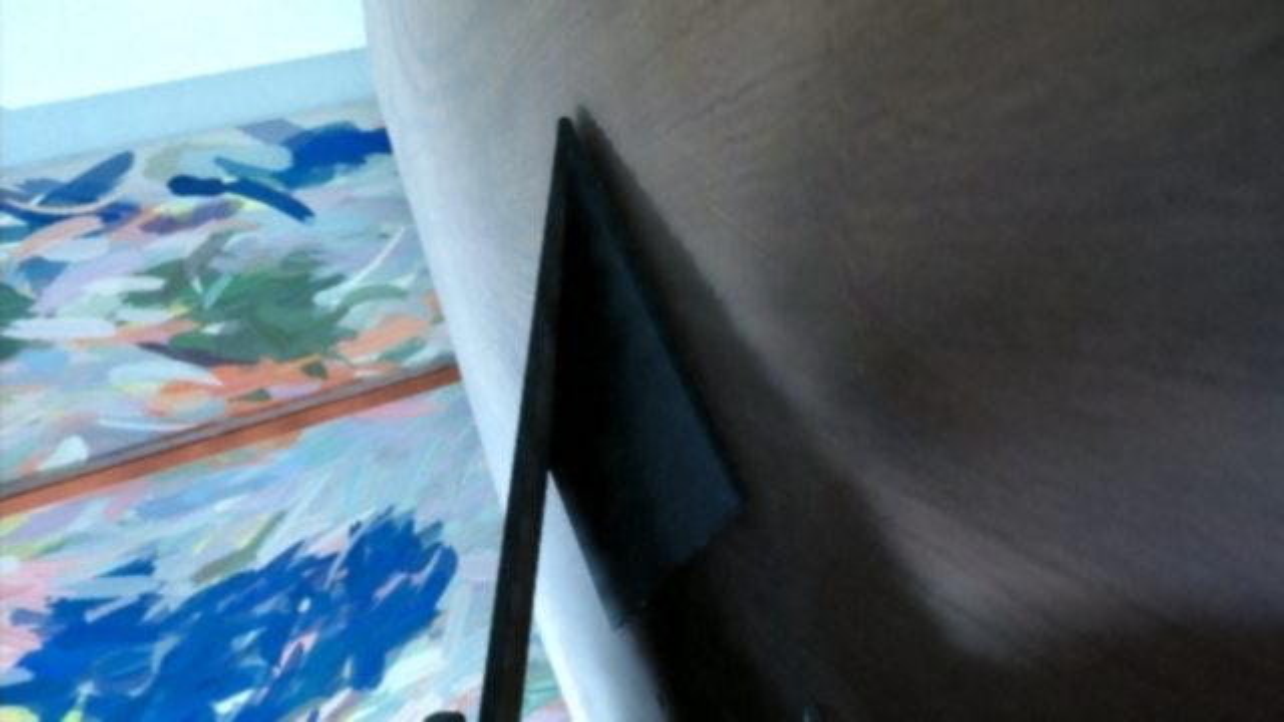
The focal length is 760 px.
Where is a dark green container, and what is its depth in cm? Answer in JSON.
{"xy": [669, 456], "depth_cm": 13.8}
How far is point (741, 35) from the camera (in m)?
0.08
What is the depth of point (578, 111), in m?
0.14
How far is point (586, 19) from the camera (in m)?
0.12
